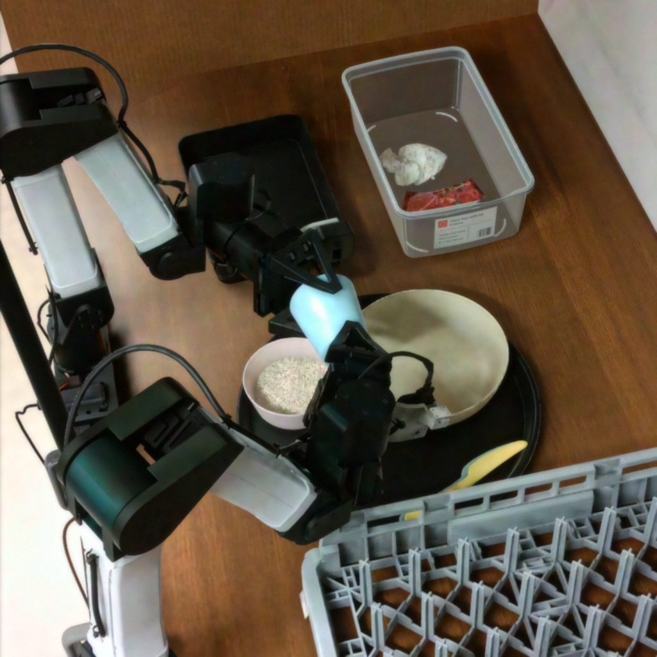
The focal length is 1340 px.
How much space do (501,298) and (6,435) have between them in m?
1.202

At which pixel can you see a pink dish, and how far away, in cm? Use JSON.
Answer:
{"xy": [297, 348], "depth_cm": 163.9}

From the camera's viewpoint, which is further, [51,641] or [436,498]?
[51,641]

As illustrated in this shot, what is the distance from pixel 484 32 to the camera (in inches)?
82.06

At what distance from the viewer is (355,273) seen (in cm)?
176.7

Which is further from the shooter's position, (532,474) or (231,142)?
(231,142)

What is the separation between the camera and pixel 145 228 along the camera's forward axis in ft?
4.870

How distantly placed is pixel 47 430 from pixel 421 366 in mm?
1125

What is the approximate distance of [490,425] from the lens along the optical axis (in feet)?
5.213

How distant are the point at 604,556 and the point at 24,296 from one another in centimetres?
164.3

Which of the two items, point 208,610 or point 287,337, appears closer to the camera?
point 208,610

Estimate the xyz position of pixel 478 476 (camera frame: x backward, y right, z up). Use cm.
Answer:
(-152.7, 17.2, -16.9)

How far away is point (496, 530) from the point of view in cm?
146.6

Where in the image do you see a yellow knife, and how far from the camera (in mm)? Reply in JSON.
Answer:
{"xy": [485, 468], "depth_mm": 1534}

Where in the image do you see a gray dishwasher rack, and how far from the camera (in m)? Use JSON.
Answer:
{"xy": [500, 520], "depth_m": 1.452}

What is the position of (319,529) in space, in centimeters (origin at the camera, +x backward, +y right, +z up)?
(-126.0, -0.9, -19.0)

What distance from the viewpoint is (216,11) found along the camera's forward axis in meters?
1.980

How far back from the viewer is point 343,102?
6.541 feet

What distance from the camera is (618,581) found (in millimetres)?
1411

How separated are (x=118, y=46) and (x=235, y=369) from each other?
60.0cm
